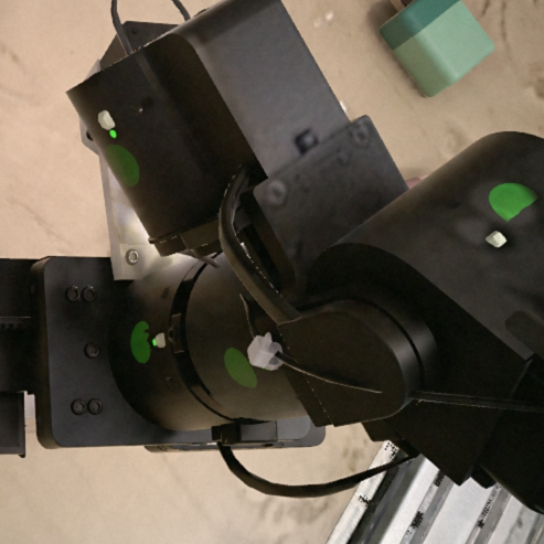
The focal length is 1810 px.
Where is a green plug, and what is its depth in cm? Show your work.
Location: (440, 31)
Edges: (394, 53), (462, 1)
Span in the image = √((462 − 394)² + (53 − 1)²) = 86 px
True span ≈ 4.4 cm
Depth = focal length × true span ÷ span in the image = 1810 × 4.4 ÷ 86 = 92.6 cm
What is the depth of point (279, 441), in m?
0.650
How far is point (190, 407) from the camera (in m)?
0.586
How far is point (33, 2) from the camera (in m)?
0.859
